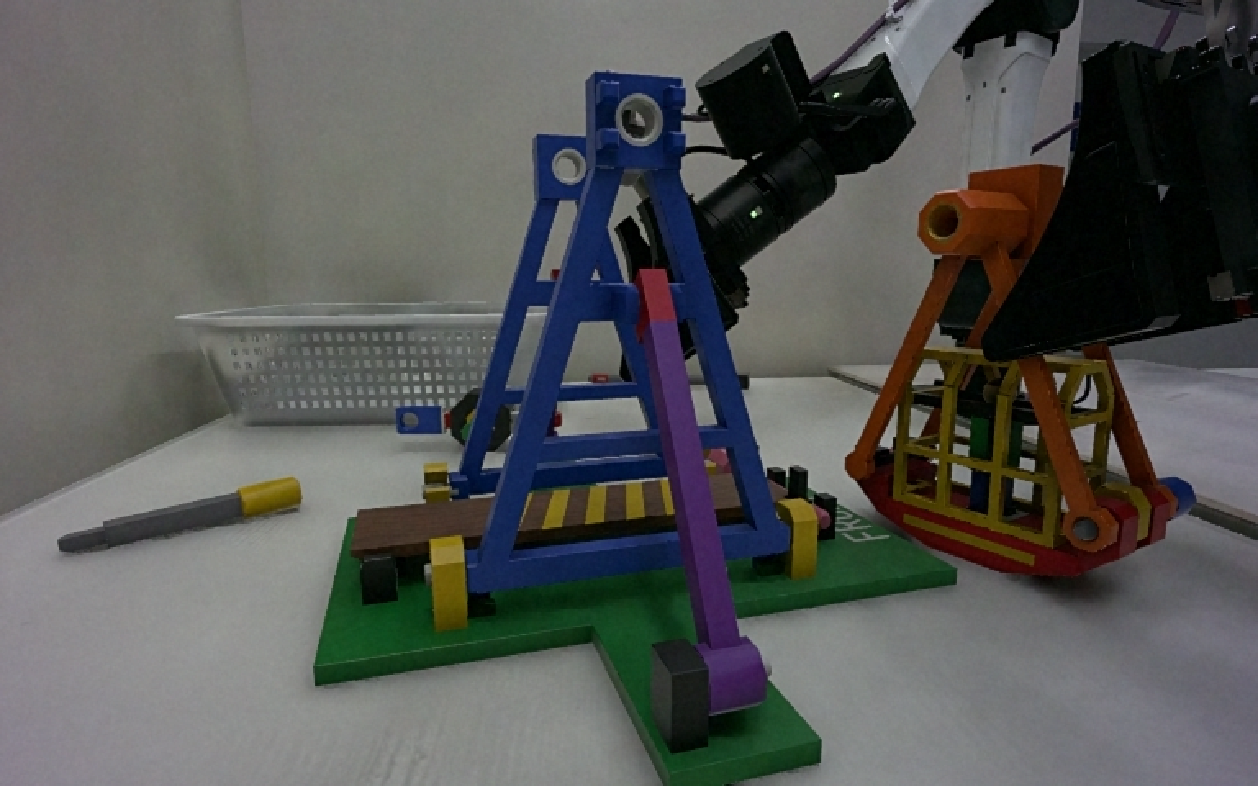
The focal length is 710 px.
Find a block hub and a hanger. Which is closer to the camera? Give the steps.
Block hub: pixel (431, 423), depth: about 58.3 cm
Hanger: pixel (995, 210), depth: about 31.1 cm
Depths: 31.1 < 58.3
Closer to the camera: hanger
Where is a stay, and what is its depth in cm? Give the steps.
Position in the image: (659, 341)
Edge pixels: (637, 271), (741, 708)
Apparent size = sqrt((741 - 637)^2 + (708 - 271)^2) = 449 px
True size: about 14.7 cm
Depth = focal length * true size / apparent size = 710 * 14.7 / 449 = 23.2 cm
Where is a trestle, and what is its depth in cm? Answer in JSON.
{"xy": [569, 148], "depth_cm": 38.1}
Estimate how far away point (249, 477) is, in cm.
51.2
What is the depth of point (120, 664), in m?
0.269
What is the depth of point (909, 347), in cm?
36.1
